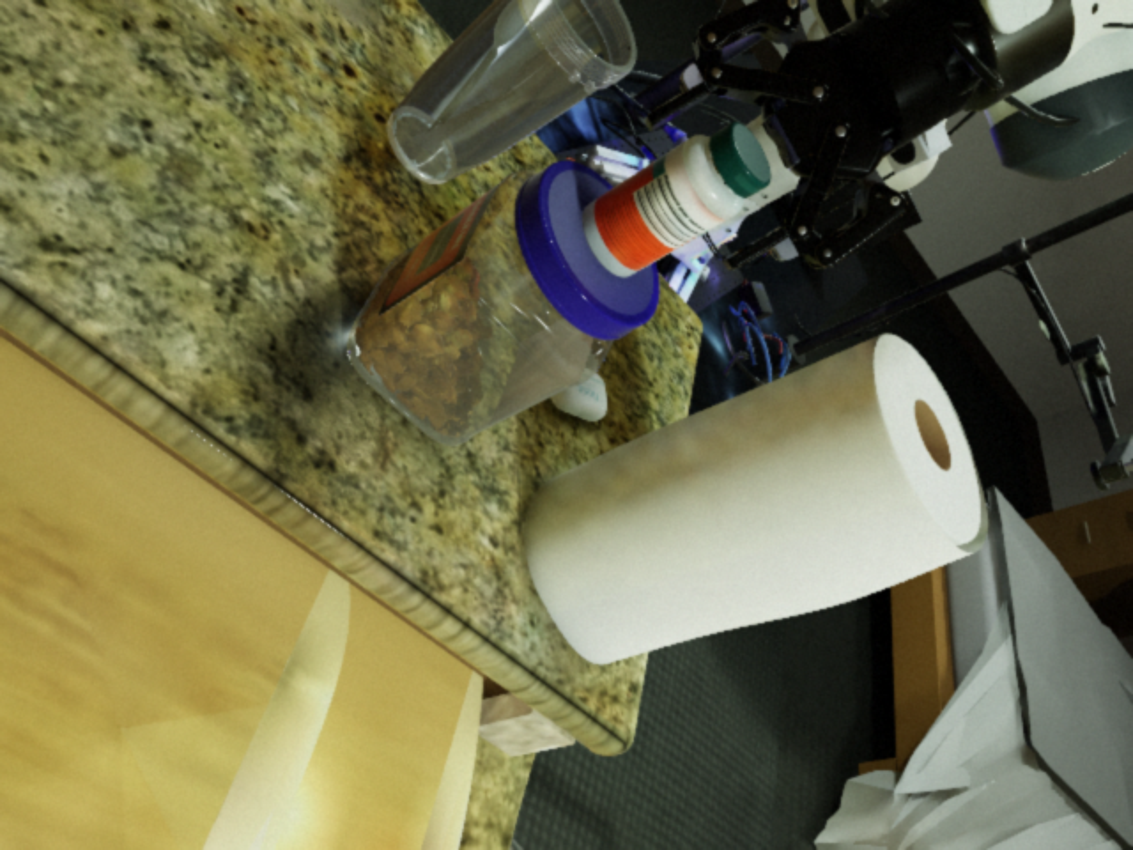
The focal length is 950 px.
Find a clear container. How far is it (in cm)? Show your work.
Position in the image: (489, 89)
Edge pixels: (472, 23), (538, 129)
Apparent size = sqrt((538 - 472)**2 + (129 - 23)**2) = 125 px
True size ~ 8.5 cm
Depth = focal length * true size / apparent size = 950 * 8.5 / 125 = 64.6 cm
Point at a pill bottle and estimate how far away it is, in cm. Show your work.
Position in the image: (684, 176)
Edge pixels: (589, 247), (718, 173)
Apparent size = sqrt((718 - 589)**2 + (247 - 173)**2) = 149 px
True size ~ 8.8 cm
Depth = focal length * true size / apparent size = 950 * 8.8 / 149 = 56.1 cm
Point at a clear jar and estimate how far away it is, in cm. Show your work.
Position in the image: (452, 372)
Edge pixels: (428, 235), (517, 414)
Apparent size = sqrt((517 - 428)**2 + (414 - 235)**2) = 200 px
True size ~ 13.5 cm
Depth = focal length * true size / apparent size = 950 * 13.5 / 200 = 64.1 cm
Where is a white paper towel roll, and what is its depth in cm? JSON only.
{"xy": [804, 510], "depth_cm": 55.6}
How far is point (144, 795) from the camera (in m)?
0.524
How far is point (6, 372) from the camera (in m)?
0.549
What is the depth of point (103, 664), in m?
0.532
